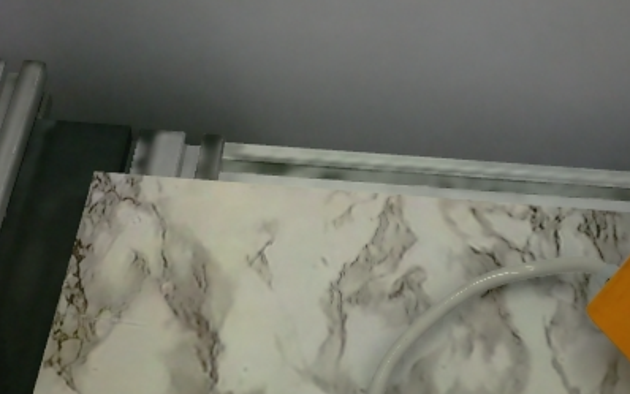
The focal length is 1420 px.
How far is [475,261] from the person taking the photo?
60.0cm

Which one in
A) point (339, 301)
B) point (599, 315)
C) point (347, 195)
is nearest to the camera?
point (599, 315)

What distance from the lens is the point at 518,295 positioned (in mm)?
588

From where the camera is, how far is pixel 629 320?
0.530 meters

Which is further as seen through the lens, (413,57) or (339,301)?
(413,57)

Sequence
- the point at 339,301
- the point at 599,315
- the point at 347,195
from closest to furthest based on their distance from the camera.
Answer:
1. the point at 599,315
2. the point at 339,301
3. the point at 347,195

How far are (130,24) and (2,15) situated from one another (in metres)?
0.061

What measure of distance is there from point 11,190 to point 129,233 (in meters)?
0.069

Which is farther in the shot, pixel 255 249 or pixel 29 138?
pixel 29 138

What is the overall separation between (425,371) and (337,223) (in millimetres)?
83

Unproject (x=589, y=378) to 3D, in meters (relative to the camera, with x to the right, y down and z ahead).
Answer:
(0.109, 0.072, 0.561)

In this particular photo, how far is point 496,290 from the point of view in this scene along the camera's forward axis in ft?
1.935

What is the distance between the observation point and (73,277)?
1.950 ft

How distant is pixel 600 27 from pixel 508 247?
0.112m

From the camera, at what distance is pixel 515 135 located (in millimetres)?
689

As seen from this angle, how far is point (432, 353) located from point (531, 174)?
126 mm

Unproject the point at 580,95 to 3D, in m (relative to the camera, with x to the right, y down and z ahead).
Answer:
(0.125, -0.048, 0.666)

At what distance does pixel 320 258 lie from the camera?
1.971 ft

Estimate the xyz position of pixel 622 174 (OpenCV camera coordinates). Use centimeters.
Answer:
(14.3, -1.0, 65.7)

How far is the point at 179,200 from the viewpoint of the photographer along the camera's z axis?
0.622m

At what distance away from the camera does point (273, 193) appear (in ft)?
2.049

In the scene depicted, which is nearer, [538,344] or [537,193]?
[538,344]

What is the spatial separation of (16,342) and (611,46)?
29.4 centimetres
